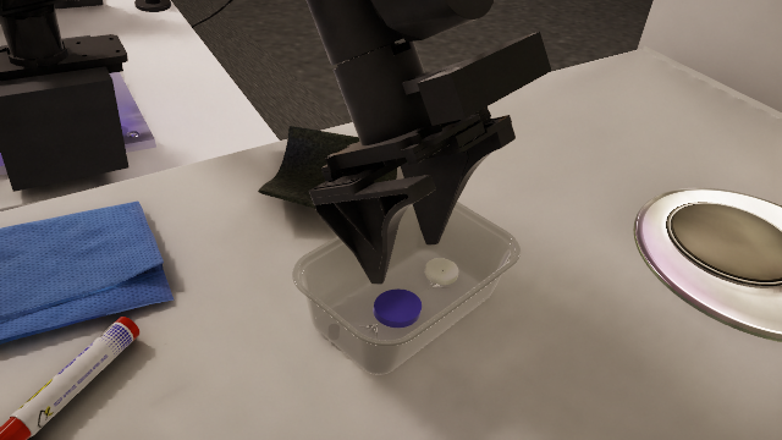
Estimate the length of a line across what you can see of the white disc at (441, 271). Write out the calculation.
Actual size ≈ 2.9 cm
Edges: (425, 271), (458, 271)
Size in the image = 458 − 425 = 33 px
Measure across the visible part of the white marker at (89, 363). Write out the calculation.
Actual size ≈ 9.7 cm
Edges: (23, 423), (135, 323)
Size in the image = √((135 − 23)² + (423 − 323)²) = 150 px
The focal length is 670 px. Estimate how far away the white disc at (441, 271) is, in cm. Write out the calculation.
Distance = focal length × actual size ÷ size in the image = 670 × 2.9 ÷ 33 = 58.9 cm
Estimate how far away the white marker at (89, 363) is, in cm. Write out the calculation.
Distance = focal length × actual size ÷ size in the image = 670 × 9.7 ÷ 150 = 43.3 cm
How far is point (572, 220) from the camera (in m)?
0.670
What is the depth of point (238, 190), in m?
0.663
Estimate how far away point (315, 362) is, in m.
0.502
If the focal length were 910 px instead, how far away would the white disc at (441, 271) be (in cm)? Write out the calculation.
Distance = focal length × actual size ÷ size in the image = 910 × 2.9 ÷ 33 = 80.0 cm
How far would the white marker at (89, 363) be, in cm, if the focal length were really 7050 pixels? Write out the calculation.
Distance = focal length × actual size ÷ size in the image = 7050 × 9.7 ÷ 150 = 455.9 cm
